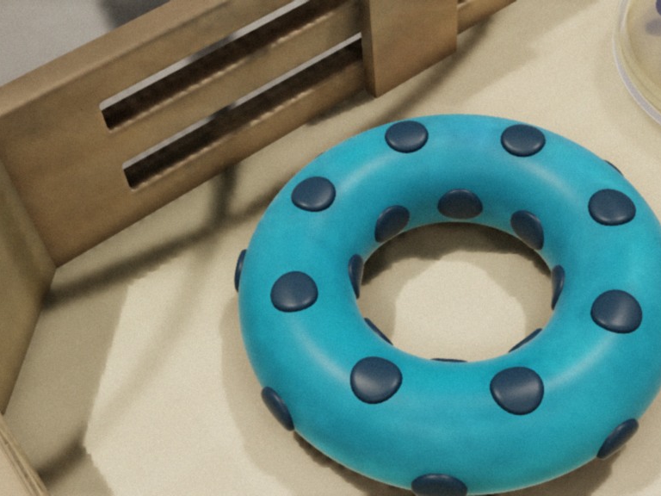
The blue ring @ x=303, y=374 and the spot at pixel x=602, y=85: which one is nearer to the camera? -> The blue ring @ x=303, y=374.
Kindly provide the distance between the blue ring @ x=303, y=374 and the spot at pixel x=425, y=171. -> 6.0 cm.
What's the camera's distance to the spot at pixel x=624, y=92? -> 27.3 cm.
How far are the spot at pixel x=128, y=353 and the spot at pixel x=624, y=92 from each other? -> 15.0 cm.
Check whether the spot at pixel x=525, y=83 lies at a greater depth than the spot at pixel x=108, y=331. -> Yes.
Give me the depth of the spot at pixel x=128, y=353. -> 23.4 cm.
